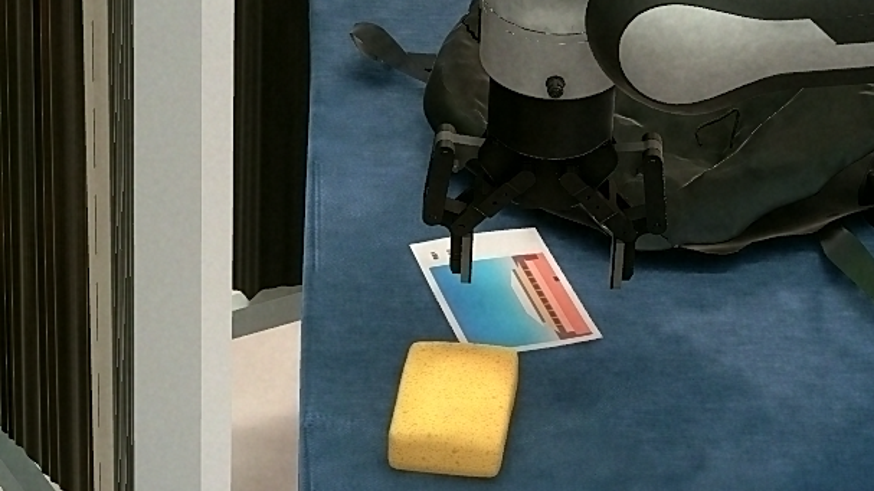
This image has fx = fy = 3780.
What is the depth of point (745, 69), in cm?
206.3
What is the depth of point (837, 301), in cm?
249.1
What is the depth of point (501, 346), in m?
2.421
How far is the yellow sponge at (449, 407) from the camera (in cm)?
233.4
